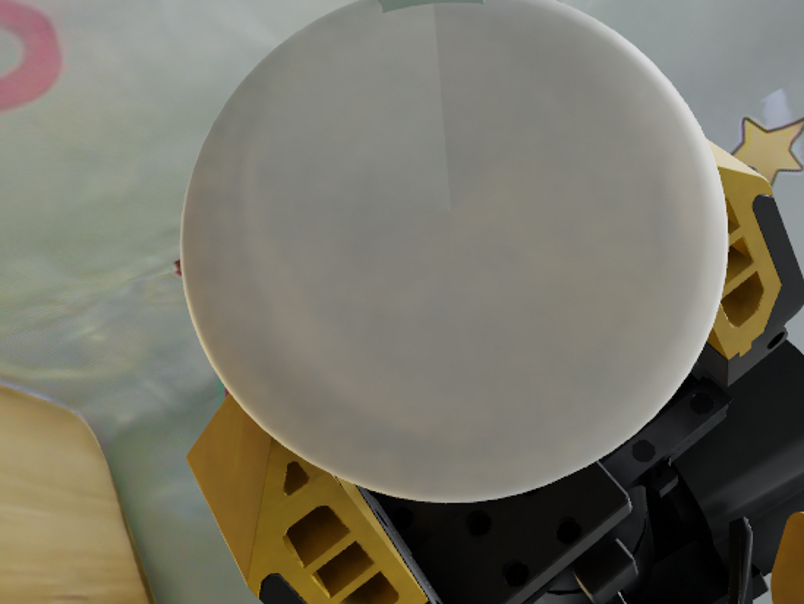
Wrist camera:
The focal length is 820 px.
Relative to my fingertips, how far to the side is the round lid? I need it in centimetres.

right 1.0 cm

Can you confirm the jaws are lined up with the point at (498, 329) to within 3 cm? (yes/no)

yes

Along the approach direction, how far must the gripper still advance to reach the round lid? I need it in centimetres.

5.3 cm

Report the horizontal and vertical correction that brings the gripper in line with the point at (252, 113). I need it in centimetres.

left 2.1 cm, up 3.4 cm

